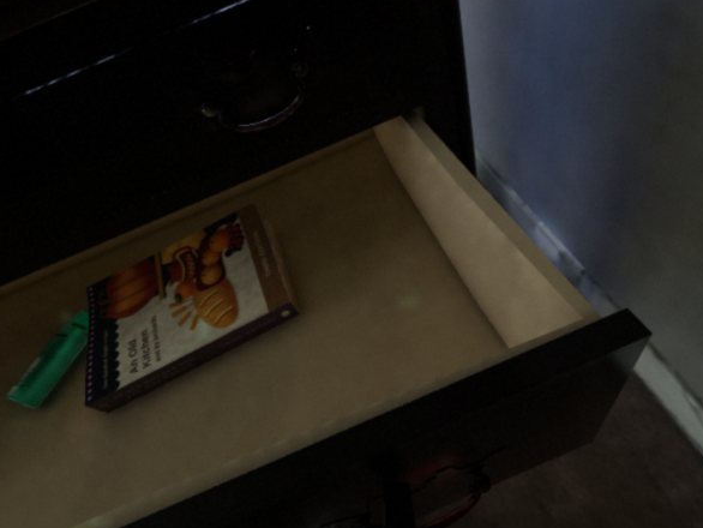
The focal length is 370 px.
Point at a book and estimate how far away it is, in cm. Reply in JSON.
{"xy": [191, 318], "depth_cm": 34.7}
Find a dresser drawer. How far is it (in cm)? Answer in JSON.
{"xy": [41, 181], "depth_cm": 23.5}
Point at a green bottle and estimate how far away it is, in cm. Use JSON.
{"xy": [71, 336], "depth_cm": 39.3}
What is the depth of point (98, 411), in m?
0.333
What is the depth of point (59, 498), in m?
0.299
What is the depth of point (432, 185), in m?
0.287
